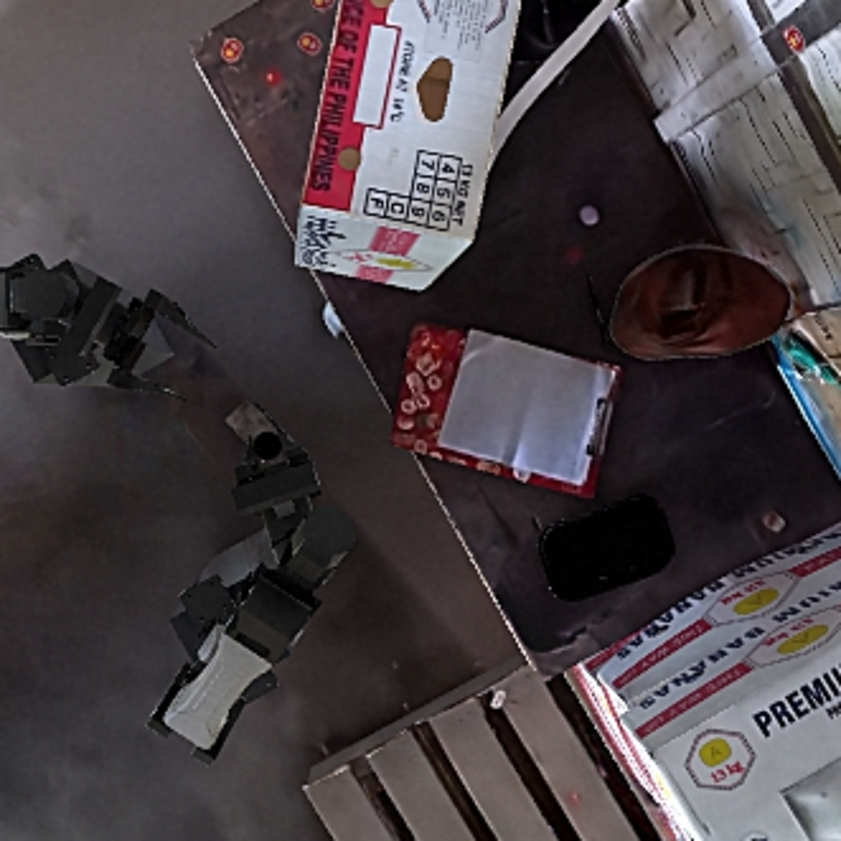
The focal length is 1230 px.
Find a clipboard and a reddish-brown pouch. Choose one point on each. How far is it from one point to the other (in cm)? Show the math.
Clipboard: at (499, 402), depth ≈ 200.4 cm
Reddish-brown pouch: at (654, 301), depth ≈ 186.6 cm
Gap in the image plane ≈ 26.0 cm
Depth gap = 200.4 − 186.6 = 13.8 cm
Straight-line distance = √(gap in the image plane² + depth gap²) = √(26.0² + 13.8²) = 29.4 cm
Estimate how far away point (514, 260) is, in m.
2.011
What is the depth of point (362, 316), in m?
2.008
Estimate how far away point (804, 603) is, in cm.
175.7
